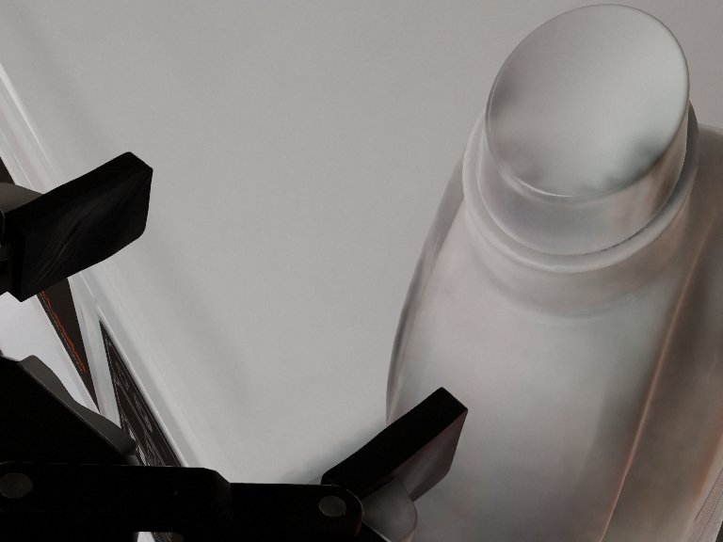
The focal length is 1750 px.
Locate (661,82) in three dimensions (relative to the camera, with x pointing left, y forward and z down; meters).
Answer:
(-0.067, 0.393, -0.042)

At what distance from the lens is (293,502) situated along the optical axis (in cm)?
31.8

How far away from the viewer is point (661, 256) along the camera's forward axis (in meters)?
0.428

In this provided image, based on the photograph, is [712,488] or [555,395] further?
[712,488]

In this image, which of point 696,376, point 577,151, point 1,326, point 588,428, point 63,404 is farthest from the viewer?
point 1,326

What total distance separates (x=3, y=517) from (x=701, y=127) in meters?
0.235

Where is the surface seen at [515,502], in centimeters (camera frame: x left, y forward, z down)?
(-3.8, 43.5, 5.8)

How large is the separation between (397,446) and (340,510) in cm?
2.4

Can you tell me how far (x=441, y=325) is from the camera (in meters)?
0.443

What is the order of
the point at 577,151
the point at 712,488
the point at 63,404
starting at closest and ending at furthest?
the point at 63,404 → the point at 577,151 → the point at 712,488

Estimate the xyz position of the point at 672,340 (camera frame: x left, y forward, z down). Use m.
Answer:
(-0.081, 0.456, 0.018)

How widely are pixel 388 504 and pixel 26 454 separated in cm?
6.8

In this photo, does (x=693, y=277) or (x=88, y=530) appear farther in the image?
(x=693, y=277)

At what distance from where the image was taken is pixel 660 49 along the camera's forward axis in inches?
15.58

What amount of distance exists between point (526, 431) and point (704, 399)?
0.061 m

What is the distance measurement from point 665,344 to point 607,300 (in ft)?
0.067

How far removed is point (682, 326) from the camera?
1.500 ft

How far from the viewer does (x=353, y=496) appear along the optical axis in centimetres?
32.2

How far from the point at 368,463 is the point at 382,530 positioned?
0.014 m

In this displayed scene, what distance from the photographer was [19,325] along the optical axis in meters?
1.109

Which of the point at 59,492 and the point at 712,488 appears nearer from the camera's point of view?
the point at 59,492

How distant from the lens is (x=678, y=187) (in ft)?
1.353

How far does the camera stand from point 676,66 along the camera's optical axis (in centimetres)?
39.3
